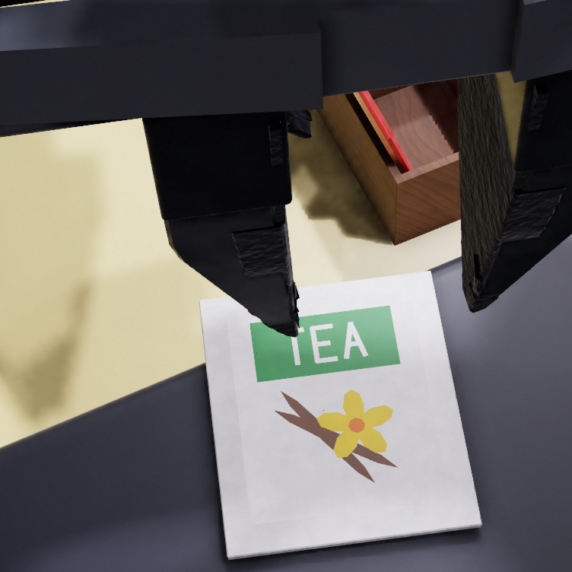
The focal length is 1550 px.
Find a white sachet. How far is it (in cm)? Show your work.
Pixel: (385, 458)
Edges: (213, 430), (456, 399)
Size in pixels = √((456 - 213)² + (430 - 399)²) = 245 px
Actual size ≈ 6.4 cm
Depth = focal length × actual size / size in pixels = 1550 × 6.4 / 245 = 40.5 cm
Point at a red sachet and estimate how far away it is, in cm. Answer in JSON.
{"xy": [395, 146], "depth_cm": 67.7}
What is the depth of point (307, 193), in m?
0.750
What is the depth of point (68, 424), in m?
0.413
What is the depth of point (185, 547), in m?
0.393
